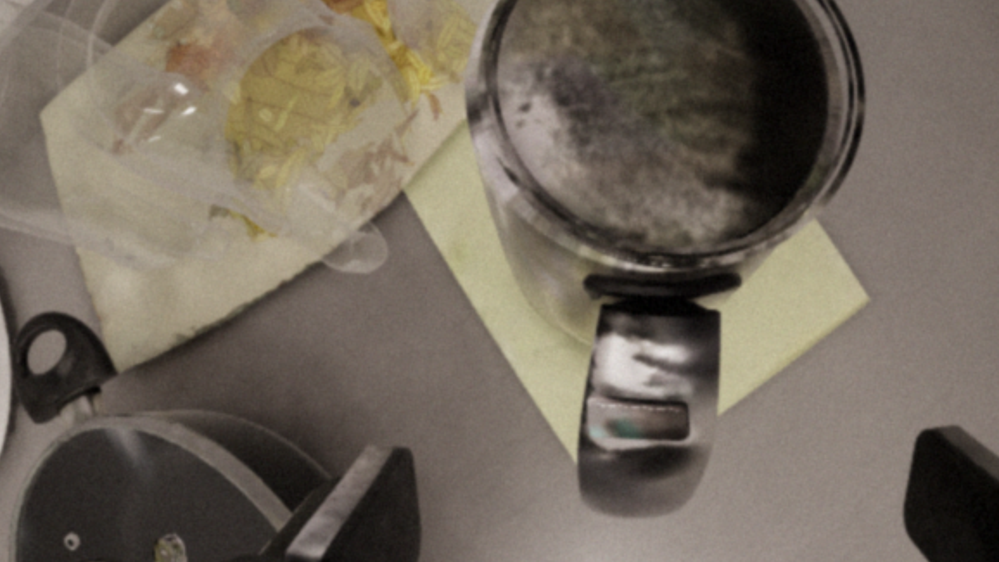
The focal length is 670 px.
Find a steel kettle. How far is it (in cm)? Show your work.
Pixel: (610, 146)
Edge pixels: (466, 119), (763, 261)
Size in pixels = √((763 − 466)² + (261 − 119)²) = 329 px
Real size ≈ 9.5 cm
Depth = focal length × real size ÷ size in pixels = 670 × 9.5 ÷ 329 = 19.3 cm
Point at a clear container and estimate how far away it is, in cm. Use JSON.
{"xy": [208, 123], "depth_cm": 21.4}
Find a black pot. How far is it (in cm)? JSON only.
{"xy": [66, 379], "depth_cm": 28.9}
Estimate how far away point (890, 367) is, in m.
0.394
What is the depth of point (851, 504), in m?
0.376
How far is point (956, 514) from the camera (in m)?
0.084
